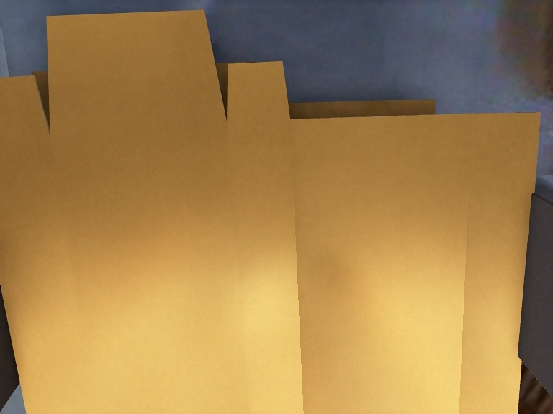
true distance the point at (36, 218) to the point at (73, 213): 0.5 centimeters.
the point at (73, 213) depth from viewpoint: 8.7 centimeters.
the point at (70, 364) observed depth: 9.3 centimeters.
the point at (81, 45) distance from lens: 8.1 centimeters.
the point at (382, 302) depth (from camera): 9.5 centimeters.
